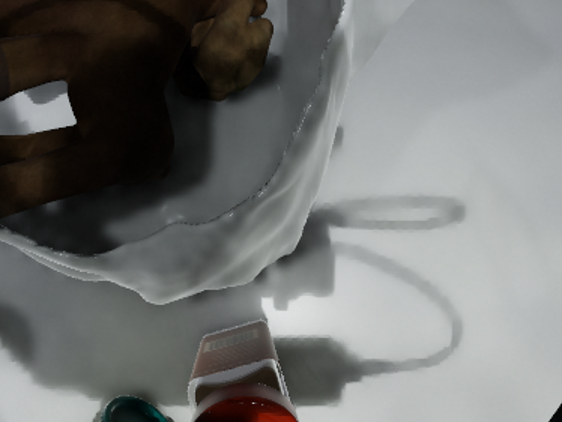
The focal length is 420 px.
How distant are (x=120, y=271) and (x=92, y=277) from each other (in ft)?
0.09

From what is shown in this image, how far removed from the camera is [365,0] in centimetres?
13.4

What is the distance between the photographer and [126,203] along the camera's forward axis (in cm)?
23.6

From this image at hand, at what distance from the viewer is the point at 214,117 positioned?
0.786 feet

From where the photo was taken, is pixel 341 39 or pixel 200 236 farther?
pixel 200 236

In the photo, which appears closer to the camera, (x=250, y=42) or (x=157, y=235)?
(x=157, y=235)

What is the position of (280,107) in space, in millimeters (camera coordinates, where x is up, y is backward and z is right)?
(62, -243, 0)

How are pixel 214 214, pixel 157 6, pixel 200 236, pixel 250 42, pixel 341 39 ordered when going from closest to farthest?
pixel 341 39, pixel 200 236, pixel 157 6, pixel 250 42, pixel 214 214

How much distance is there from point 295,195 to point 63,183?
4.15 inches

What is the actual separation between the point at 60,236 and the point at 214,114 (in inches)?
4.74

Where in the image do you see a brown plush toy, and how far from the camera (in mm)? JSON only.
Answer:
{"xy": [178, 11], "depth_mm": 185}

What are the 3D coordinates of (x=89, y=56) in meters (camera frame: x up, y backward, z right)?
(0.074, -0.174, -0.090)

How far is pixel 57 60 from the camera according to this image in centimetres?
16.3

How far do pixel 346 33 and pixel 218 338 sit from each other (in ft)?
0.57

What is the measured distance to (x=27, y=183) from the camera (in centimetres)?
16.3

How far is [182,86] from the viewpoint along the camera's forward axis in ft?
0.76

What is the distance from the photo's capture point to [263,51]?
8.53 inches

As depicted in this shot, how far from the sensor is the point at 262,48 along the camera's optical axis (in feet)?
0.71
